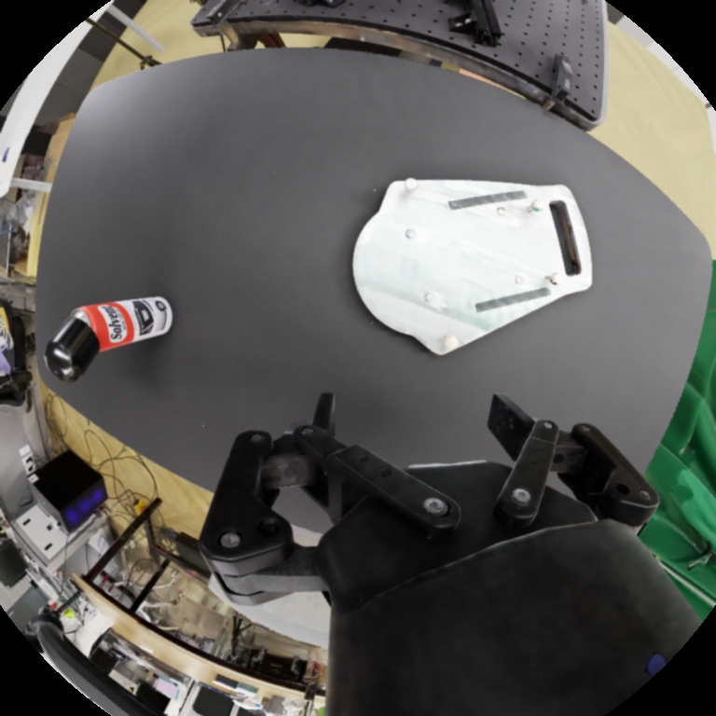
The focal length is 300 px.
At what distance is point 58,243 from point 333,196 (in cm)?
56.2

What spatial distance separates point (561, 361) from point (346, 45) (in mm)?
926

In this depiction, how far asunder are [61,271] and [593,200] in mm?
877

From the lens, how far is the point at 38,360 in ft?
1.357

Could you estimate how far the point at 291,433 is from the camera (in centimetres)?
11.7

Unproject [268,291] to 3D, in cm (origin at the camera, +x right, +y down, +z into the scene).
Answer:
(-10.4, -7.7, 33.1)

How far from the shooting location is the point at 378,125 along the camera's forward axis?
273mm

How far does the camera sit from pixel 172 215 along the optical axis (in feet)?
1.043

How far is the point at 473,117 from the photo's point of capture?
257mm

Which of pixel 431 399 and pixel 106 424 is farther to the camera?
pixel 106 424

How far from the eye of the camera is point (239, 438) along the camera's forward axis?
0.330 ft

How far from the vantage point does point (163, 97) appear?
271mm

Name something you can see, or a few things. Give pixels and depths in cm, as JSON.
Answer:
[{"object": "pale board", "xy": [439, 277], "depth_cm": 29.1}, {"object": "black lid", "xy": [61, 355], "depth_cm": 17.6}]

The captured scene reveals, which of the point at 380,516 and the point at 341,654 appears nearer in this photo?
the point at 341,654

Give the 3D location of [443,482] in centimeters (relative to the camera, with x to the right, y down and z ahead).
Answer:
(2.6, 3.8, 8.4)

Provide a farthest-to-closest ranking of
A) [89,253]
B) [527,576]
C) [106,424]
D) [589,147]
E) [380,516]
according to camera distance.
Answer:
[106,424] → [89,253] → [589,147] → [380,516] → [527,576]

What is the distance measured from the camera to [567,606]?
0.81 inches

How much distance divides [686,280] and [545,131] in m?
0.332
